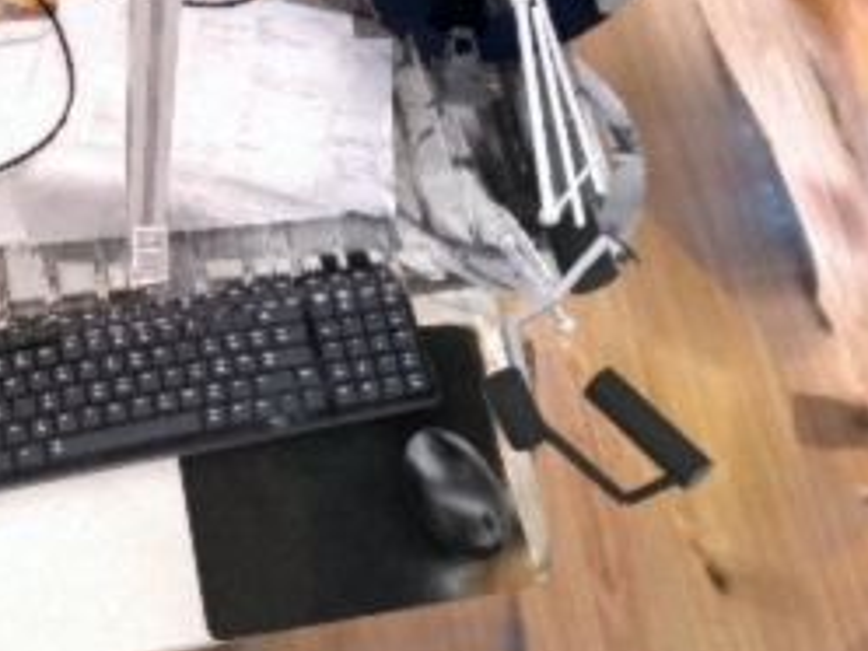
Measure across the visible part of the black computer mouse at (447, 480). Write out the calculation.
Real span ≈ 11.3 cm
Edges: (416, 434), (496, 555)
Span in pixels = sqrt((496 - 416)^2 + (555 - 434)^2) = 145 px
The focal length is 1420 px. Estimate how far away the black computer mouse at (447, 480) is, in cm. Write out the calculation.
Distance = focal length * real span / span in pixels = 1420 * 11.3 / 145 = 110.7 cm
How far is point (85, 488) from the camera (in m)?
1.088
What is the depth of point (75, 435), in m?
1.080
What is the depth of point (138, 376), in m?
1.106
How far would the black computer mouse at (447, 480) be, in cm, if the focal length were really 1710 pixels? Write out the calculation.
Distance = focal length * real span / span in pixels = 1710 * 11.3 / 145 = 133.3 cm
